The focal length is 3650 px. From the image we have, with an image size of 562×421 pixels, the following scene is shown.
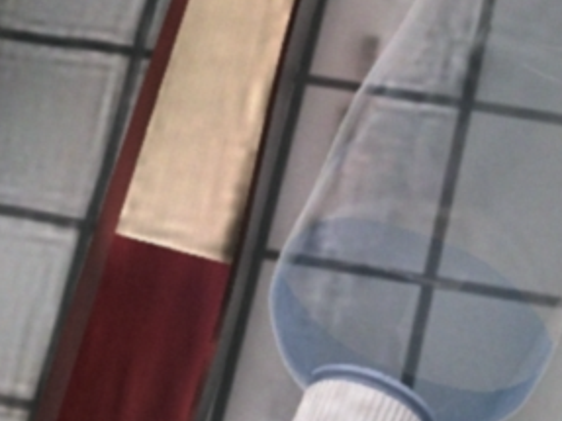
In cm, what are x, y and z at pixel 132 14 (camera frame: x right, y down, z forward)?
(-3.4, -4.5, 84.0)

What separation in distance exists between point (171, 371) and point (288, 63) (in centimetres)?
8.3

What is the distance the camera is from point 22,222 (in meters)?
0.81

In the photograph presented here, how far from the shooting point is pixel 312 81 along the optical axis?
0.83 meters

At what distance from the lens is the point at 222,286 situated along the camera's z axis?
78.1 centimetres

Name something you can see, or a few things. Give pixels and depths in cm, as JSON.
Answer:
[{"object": "clear plastic bottle", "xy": [506, 91], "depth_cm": 75.4}]

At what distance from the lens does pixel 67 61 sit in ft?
2.73

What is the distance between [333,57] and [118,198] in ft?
0.23

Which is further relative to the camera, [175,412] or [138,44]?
[138,44]

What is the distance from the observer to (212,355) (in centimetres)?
77.4

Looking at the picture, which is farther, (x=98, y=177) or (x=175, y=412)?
(x=98, y=177)

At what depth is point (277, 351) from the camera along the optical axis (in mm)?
791

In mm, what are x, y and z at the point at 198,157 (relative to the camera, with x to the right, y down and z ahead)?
(-18, -12, 797)

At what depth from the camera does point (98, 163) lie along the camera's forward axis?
818 mm

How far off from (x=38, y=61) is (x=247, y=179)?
68 millimetres

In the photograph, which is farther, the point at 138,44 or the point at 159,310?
the point at 138,44

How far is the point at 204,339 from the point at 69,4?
10.5 centimetres

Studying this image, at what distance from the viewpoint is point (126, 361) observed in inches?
30.46
